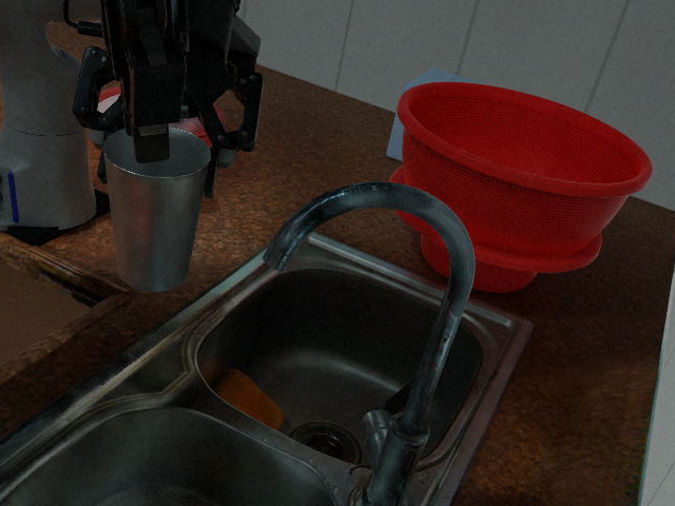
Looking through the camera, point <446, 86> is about 1214mm away.
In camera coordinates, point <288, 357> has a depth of 1197mm.
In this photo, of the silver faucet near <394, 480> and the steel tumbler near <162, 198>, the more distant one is the silver faucet.
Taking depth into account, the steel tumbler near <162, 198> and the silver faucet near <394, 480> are 367mm apart.
